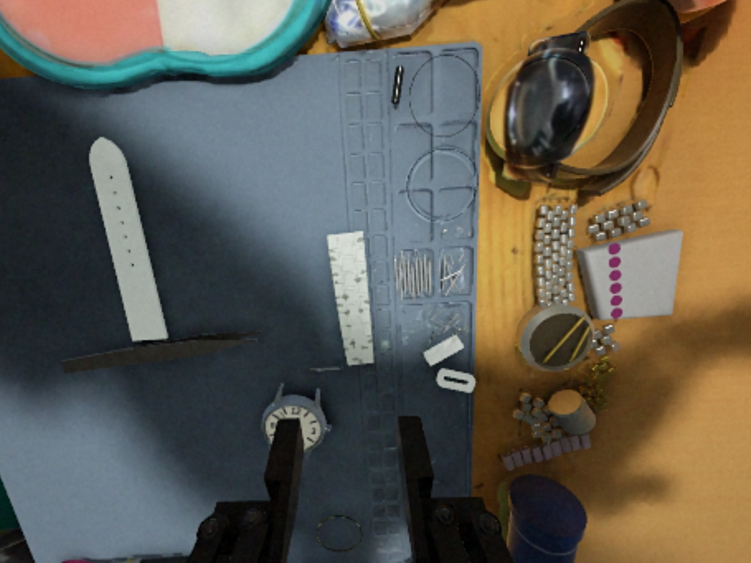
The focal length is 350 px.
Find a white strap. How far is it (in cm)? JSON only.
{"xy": [136, 284], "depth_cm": 17.4}
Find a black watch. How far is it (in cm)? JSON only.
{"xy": [563, 76], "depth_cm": 13.2}
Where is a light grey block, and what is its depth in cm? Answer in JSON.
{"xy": [618, 293], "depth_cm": 17.2}
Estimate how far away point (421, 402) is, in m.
0.199
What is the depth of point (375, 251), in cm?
17.6
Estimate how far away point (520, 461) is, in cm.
20.6
